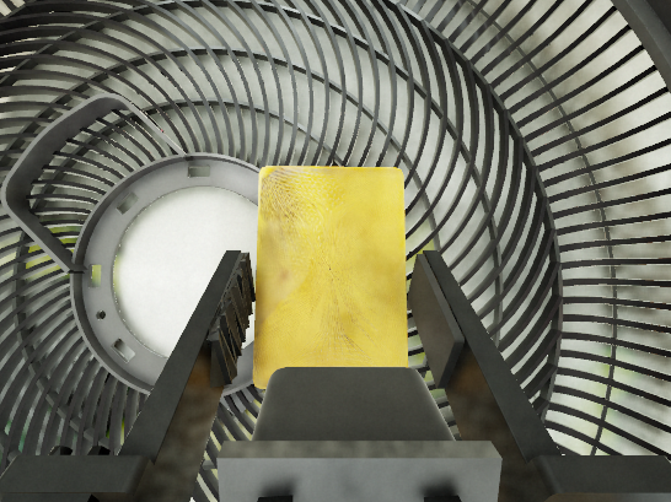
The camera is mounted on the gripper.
> Depth of the black round fan guard located at (x=667, y=11) from the viewer in centimetres? No need to be exact.
13cm
> Between the point at (x=384, y=307) and the point at (x=11, y=107), which is further from where the shot was taken?
The point at (x=11, y=107)
> How far off is the point at (x=37, y=155) from whoever took this picture in centimetres? No need to be exact.
16cm
> How much distance separates the camera from the point at (x=588, y=0) in centimetres? No need to be exact.
15cm
> In this picture, how far from the camera is the point at (x=15, y=390) in centimetres? No need to be exact.
15cm
> Give me the direct distance from the point at (x=384, y=307) to the point at (x=15, y=390). Measure in centimetres. No need to be exact.
20cm
> Give me the range from the camera to the point at (x=92, y=236). Measure in centimetres. No need to be exact.
16cm
